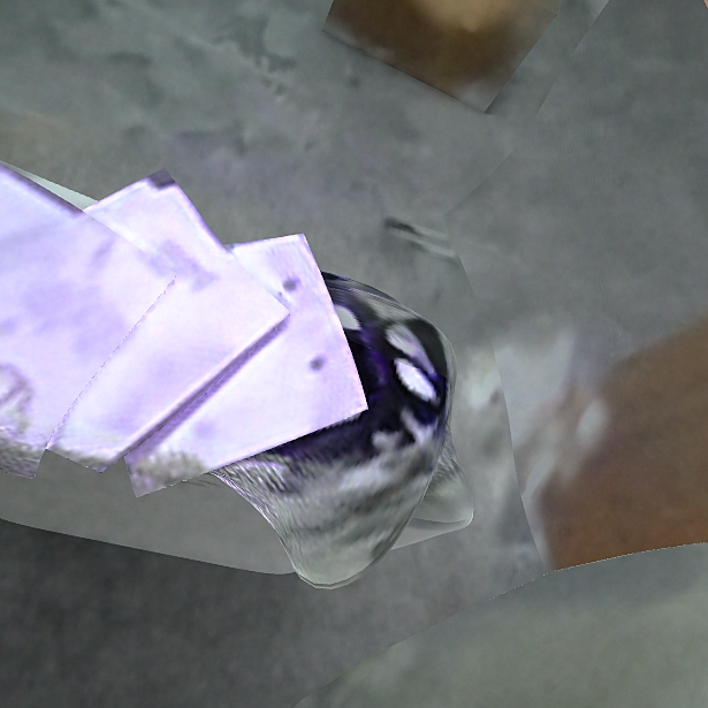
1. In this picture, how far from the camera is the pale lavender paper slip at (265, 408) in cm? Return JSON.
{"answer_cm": 35.0}
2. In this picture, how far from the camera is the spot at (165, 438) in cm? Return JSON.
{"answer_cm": 32.8}
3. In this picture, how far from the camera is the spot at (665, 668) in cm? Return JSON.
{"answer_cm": 20.4}
